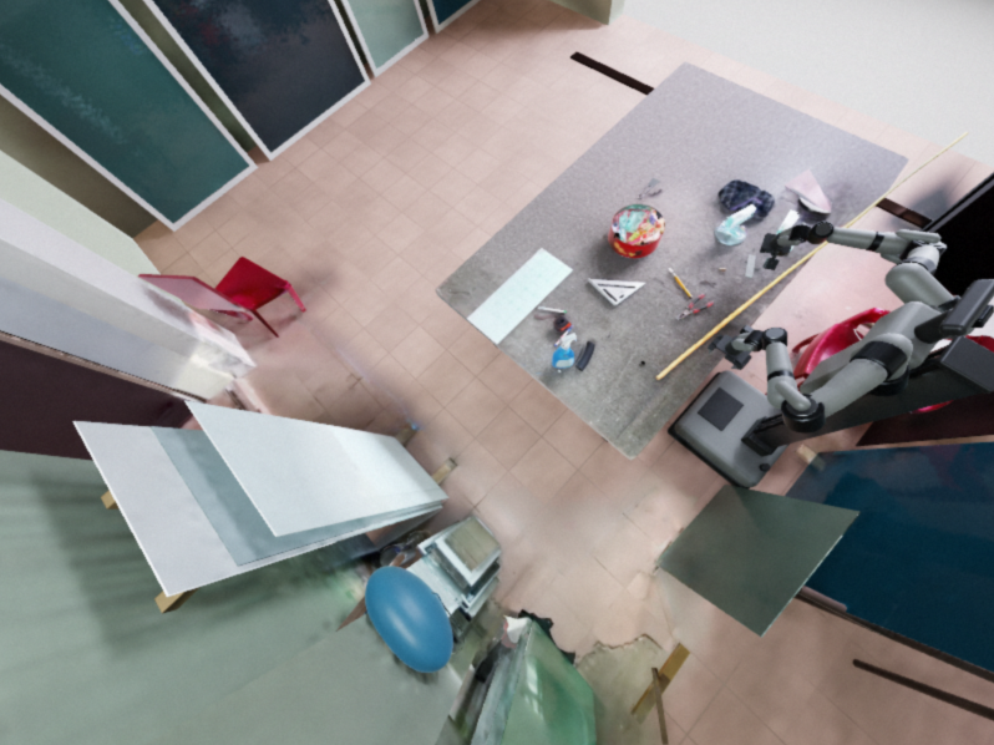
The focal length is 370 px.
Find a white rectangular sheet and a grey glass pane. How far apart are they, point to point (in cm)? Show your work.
White rectangular sheet: at (491, 314), depth ~ 172.9 cm
Grey glass pane: at (762, 572), depth ~ 145.6 cm
Gap in the image plane ~ 150.8 cm
Depth gap = 172.9 - 145.6 = 27.3 cm
Straight-line distance = sqrt(gap in the image plane**2 + depth gap**2) = sqrt(150.8**2 + 27.3**2) = 153.3 cm
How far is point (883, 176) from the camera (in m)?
1.735
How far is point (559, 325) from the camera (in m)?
1.635
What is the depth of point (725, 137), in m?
1.913
